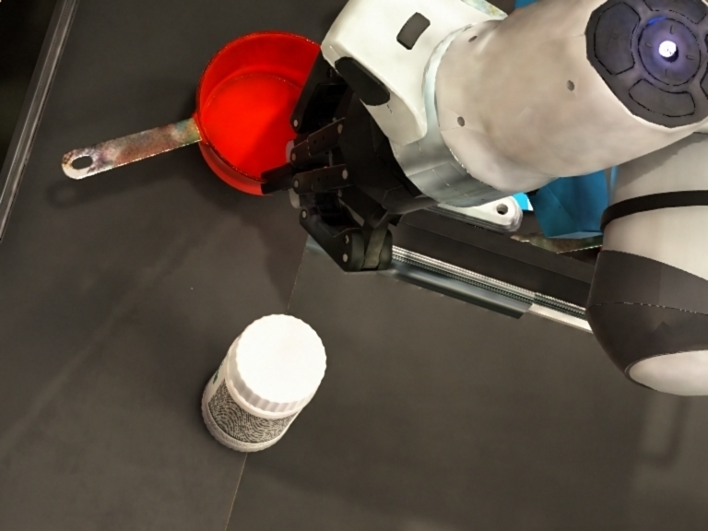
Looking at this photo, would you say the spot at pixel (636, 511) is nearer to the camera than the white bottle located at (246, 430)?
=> no
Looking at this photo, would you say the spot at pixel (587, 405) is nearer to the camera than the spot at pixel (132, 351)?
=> no
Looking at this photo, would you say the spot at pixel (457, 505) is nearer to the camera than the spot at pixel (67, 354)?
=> no
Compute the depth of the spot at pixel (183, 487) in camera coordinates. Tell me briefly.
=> The z-distance from the camera to the spot at pixel (183, 487) is 150cm.
